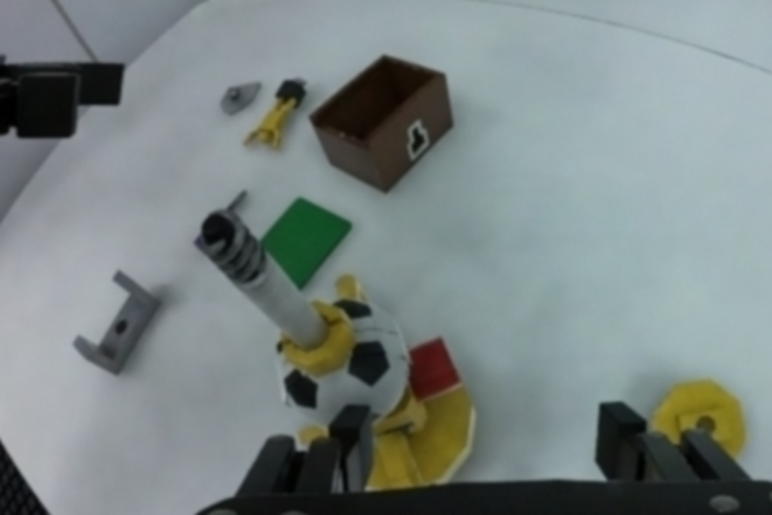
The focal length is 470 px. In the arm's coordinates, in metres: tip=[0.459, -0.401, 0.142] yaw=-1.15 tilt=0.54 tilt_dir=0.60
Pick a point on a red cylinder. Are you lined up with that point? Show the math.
Red cylinder: at (436, 382)
Going straight down, the gripper lands at: (496, 473)
Error right in the image ≈ -0.020 m
Error up in the image ≈ 0.029 m
Image right, in the arm's axes = (cos(yaw), sin(yaw)) = (cos(-1.15), sin(-1.15)) = (0.408, -0.913)
Image up, in the arm's axes = (-sin(yaw), cos(yaw)) = (0.913, 0.408)
Move = error right * image right + error up * image up = -0.020 * (0.408, -0.913) + 0.029 * (0.913, 0.408) = (0.018, 0.030) m
New position = tip + move = (0.459, -0.401) + (0.018, 0.030) = (0.477, -0.371) m
Length of the move = sqrt(0.018^2 + 0.030^2) = 0.035 m
Lined up (within 0.02 m)? 0.035 >= 0.02, so no
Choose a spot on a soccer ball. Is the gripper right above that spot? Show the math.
Soccer ball: at (350, 316)
Going straight down, the gripper lands at: (496, 473)
Error right in the image ≈ -0.040 m
Error up in the image ≈ 0.035 m
Image right, in the arm's axes = (cos(yaw), sin(yaw)) = (cos(-1.15), sin(-1.15)) = (0.408, -0.913)
Image up, in the arm's axes = (-sin(yaw), cos(yaw)) = (0.913, 0.408)
Move = error right * image right + error up * image up = -0.040 * (0.408, -0.913) + 0.035 * (0.913, 0.408) = (0.016, 0.051) m
New position = tip + move = (0.459, -0.401) + (0.016, 0.051) = (0.475, -0.350) m
Length of the move = sqrt(0.016^2 + 0.051^2) = 0.053 m
Lined up (within 0.02 m)? 0.053 >= 0.02, so no
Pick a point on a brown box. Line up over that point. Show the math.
Brown box: at (371, 154)
Going straight down, the gripper lands at: (496, 473)
Error right in the image ≈ -0.067 m
Error up in the image ≈ 0.180 m
Image right, in the arm's axes = (cos(yaw), sin(yaw)) = (cos(-1.15), sin(-1.15)) = (0.408, -0.913)
Image up, in the arm's axes = (-sin(yaw), cos(yaw)) = (0.913, 0.408)
Move = error right * image right + error up * image up = -0.067 * (0.408, -0.913) + 0.180 * (0.913, 0.408) = (0.137, 0.135) m
New position = tip + move = (0.459, -0.401) + (0.137, 0.135) = (0.596, -0.266) m
Length of the move = sqrt(0.137^2 + 0.135^2) = 0.192 m
Lined up already (within 0.02 m)? 0.192 >= 0.02, so no
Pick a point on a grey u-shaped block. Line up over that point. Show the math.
Grey u-shaped block: at (127, 329)
Going straight down, the gripper lands at: (496, 473)
Error right in the image ≈ -0.250 m
Error up in the image ≈ 0.081 m
Image right, in the arm's axes = (cos(yaw), sin(yaw)) = (cos(-1.15), sin(-1.15)) = (0.408, -0.913)
Image up, in the arm's axes = (-sin(yaw), cos(yaw)) = (0.913, 0.408)
Move = error right * image right + error up * image up = -0.250 * (0.408, -0.913) + 0.081 * (0.913, 0.408) = (-0.028, 0.261) m
New position = tip + move = (0.459, -0.401) + (-0.028, 0.261) = (0.431, -0.140) m
Length of the move = sqrt((-0.028)^2 + 0.261^2) = 0.262 m
Lined up already (within 0.02 m)? 0.262 >= 0.02, so no
